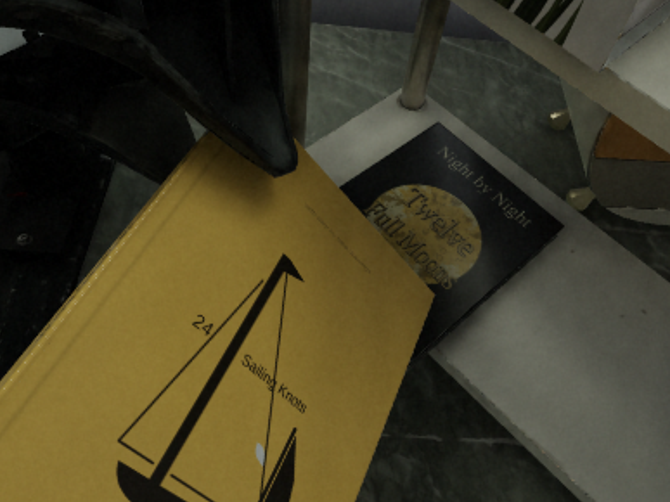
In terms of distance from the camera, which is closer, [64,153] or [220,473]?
[220,473]

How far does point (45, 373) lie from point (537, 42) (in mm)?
217

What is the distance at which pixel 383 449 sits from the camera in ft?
1.621

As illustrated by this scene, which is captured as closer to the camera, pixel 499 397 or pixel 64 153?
pixel 499 397

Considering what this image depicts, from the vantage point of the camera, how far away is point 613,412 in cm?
45.3

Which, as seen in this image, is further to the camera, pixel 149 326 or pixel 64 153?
pixel 64 153

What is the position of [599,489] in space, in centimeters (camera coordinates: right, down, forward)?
(18.4, 16.5, 42.4)

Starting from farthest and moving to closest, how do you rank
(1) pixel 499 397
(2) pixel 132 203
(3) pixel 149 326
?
1. (2) pixel 132 203
2. (1) pixel 499 397
3. (3) pixel 149 326

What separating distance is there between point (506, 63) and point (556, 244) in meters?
0.319

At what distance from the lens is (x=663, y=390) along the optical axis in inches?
18.33

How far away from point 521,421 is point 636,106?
0.283m

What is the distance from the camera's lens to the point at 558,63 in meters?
0.242

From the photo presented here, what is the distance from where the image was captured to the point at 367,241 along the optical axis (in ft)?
1.009

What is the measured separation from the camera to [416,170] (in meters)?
0.538

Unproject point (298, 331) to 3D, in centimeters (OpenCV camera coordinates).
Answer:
(-1.5, 3.5, 26.9)

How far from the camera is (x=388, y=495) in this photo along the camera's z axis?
1.562 ft

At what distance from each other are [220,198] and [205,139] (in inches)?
0.98

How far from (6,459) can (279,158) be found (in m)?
0.138

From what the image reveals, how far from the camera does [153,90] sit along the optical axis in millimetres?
293

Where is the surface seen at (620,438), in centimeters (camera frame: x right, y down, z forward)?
(20.8, 13.6, 44.3)

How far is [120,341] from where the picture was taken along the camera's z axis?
21.5 cm

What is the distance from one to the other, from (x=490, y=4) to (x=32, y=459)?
23.5cm

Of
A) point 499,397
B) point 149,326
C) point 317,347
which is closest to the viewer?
point 149,326
